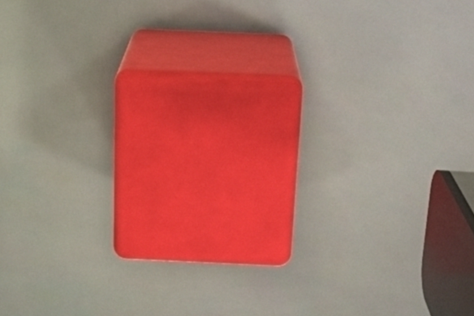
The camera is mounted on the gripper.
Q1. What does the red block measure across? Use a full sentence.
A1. The estimated width of the red block is 1.4 inches.

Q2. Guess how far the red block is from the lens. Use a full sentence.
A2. The camera is separated from the red block by 7.5 inches.

